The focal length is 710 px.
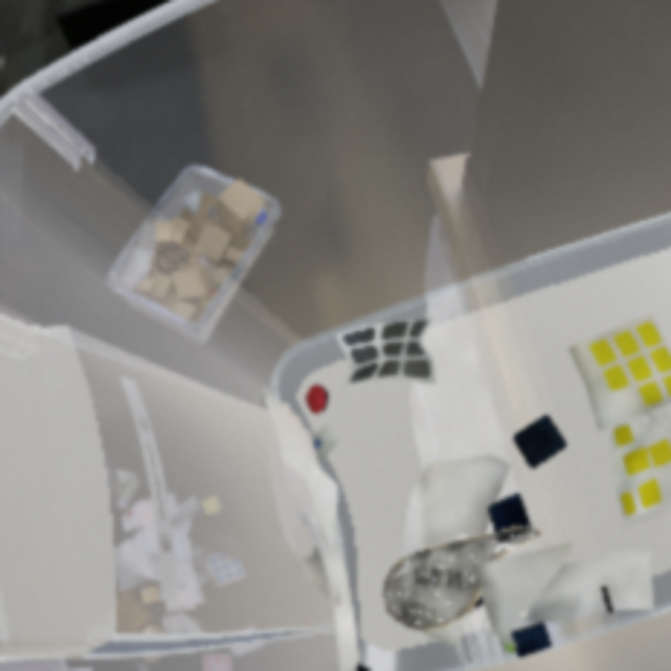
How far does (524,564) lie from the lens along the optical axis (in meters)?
0.373

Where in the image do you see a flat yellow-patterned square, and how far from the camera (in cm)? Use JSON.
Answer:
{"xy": [608, 370], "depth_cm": 42.0}

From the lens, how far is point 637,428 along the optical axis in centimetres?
40.6

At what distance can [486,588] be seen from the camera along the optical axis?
380mm

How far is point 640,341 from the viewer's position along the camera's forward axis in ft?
1.372

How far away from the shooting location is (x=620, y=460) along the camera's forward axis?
40.5 cm

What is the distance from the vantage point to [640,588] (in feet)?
1.191

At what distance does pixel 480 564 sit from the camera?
0.371 m
